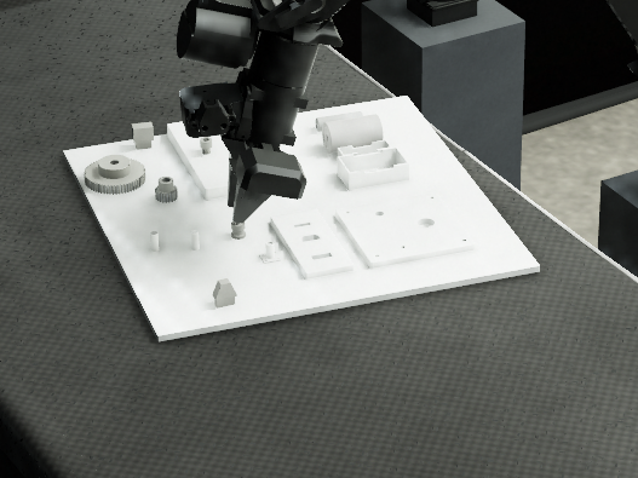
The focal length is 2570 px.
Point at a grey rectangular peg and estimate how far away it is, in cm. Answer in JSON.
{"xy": [142, 139], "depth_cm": 269.8}
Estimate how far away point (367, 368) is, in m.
2.357
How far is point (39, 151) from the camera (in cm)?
271.7
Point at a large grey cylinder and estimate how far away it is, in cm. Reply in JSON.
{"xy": [352, 133], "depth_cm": 268.4}
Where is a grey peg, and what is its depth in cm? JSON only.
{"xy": [223, 297], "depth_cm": 242.8}
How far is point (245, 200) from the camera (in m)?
2.499
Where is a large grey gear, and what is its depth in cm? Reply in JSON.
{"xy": [102, 176], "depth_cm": 263.3}
